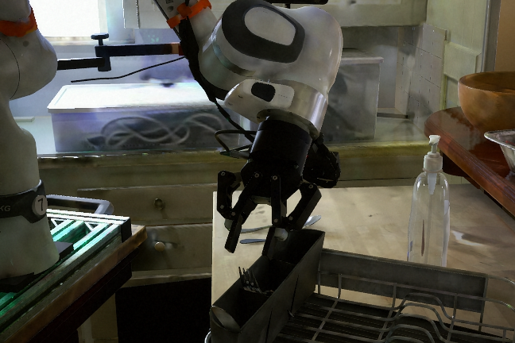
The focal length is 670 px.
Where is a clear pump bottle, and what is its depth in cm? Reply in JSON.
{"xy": [430, 226], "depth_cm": 111.3}
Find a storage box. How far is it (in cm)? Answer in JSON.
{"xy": [183, 132], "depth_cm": 203.2}
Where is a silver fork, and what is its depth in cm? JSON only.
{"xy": [248, 285], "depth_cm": 83.4}
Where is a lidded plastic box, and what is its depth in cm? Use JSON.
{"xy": [120, 102], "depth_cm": 203.2}
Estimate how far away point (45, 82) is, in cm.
112.5
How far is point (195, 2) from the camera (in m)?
0.973
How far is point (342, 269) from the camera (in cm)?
103.2
